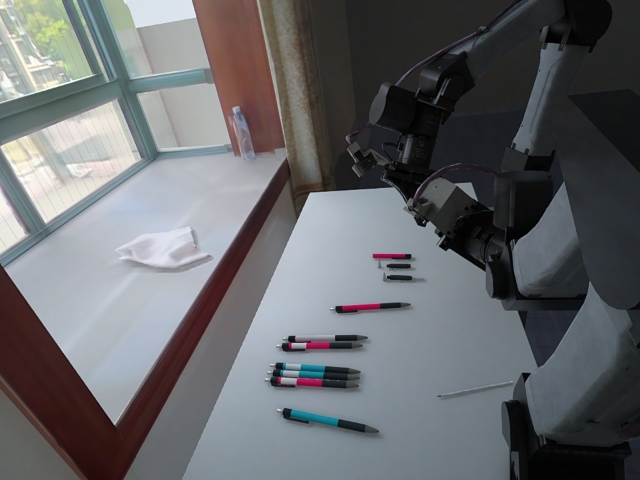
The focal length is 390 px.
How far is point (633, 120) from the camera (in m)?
0.175
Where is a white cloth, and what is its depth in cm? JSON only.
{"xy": [160, 247], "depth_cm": 118.4}
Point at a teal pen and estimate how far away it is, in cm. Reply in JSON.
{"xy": [341, 375], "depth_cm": 56.6}
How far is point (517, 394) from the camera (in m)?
0.372
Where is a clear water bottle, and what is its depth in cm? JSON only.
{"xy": [245, 144], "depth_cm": 176.9}
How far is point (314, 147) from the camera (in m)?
1.709
